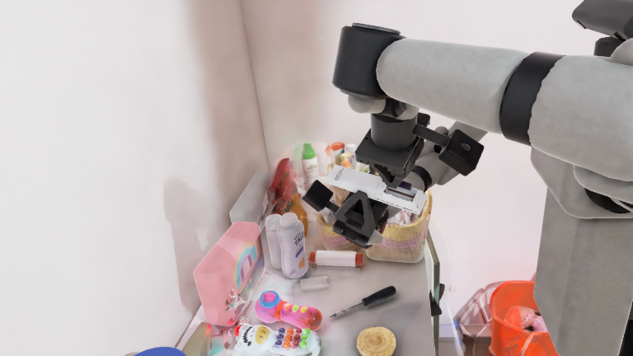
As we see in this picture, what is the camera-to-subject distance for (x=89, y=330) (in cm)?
66.2

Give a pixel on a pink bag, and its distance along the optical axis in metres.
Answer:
(224, 285), 0.874 metres

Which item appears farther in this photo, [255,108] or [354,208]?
[255,108]

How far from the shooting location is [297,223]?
0.999 meters

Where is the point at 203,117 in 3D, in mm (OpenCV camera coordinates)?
(-281, -151, 1071)

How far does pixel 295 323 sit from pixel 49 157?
0.541 metres

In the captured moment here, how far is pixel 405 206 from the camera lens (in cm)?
63.4

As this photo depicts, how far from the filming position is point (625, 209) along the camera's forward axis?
54.7 cm

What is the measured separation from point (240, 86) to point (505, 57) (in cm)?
110.7

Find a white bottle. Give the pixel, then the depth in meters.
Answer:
(297, 255), 1.015 meters

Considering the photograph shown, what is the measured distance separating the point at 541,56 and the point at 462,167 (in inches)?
9.17

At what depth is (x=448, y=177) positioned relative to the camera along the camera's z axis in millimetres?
977

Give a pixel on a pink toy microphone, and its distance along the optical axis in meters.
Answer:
[270,301], 0.893 meters

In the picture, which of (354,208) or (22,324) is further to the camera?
(354,208)

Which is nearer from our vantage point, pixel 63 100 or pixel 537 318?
pixel 63 100

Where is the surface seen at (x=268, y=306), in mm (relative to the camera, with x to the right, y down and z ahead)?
(-100, 267, 887)

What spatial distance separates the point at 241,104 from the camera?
52.42 inches

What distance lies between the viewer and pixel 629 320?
70.2 centimetres

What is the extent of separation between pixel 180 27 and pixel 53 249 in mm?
579

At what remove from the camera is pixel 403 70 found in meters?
0.349
